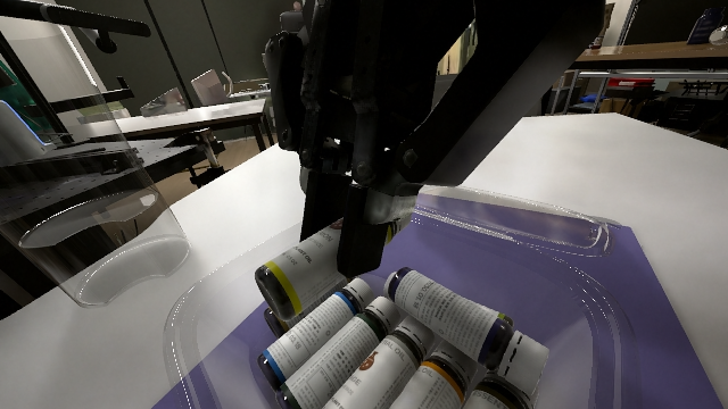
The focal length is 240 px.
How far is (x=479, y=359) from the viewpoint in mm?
113

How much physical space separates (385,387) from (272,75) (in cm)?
16.4

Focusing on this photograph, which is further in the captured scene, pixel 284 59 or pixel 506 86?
pixel 284 59

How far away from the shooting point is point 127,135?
48.49 inches

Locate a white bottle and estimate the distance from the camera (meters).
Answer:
[281,291], 0.085 meters

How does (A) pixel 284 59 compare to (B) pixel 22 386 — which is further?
(B) pixel 22 386

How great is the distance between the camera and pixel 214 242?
0.281 m

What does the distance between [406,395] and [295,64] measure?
0.548 ft

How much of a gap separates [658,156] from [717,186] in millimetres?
99

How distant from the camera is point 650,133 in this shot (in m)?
0.435

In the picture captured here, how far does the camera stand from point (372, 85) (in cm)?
7.4

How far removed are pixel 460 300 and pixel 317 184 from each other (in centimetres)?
9.4

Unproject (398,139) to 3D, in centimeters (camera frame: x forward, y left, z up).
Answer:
(9.8, -1.4, 2.6)

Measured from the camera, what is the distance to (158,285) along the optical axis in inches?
9.03

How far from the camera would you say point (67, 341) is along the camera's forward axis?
0.615 ft

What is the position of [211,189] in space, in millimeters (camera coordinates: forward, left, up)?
(417, 262, 26)

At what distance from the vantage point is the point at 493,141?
7.4 centimetres

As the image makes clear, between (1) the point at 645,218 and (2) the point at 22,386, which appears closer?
(2) the point at 22,386
